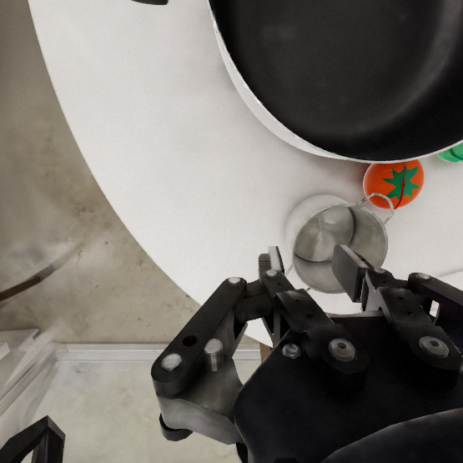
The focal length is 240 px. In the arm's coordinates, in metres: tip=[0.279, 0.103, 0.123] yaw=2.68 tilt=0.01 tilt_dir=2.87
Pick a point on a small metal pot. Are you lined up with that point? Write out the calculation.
Small metal pot: at (329, 229)
Where the gripper would land: (279, 211)
Error right in the picture ~ 0.062 m
Error up in the picture ~ -0.024 m
Picture right, in the arm's axes = (cos(yaw), sin(yaw)) = (cos(2.68), sin(2.68)) = (-0.895, 0.445)
Picture up, in the arm's axes = (-sin(yaw), cos(yaw)) = (-0.445, -0.895)
Move = error right * picture right + error up * picture up = 0.062 * (-0.895, 0.445) + (-0.024) * (-0.445, -0.895) = (-0.045, 0.049) m
New position = tip + move = (0.279, 0.103) + (-0.045, 0.049) = (0.234, 0.152) m
Distance to move = sqrt((-0.045)**2 + 0.049**2) = 0.067 m
Lined up (within 0.02 m)? 0.067 >= 0.02, so no
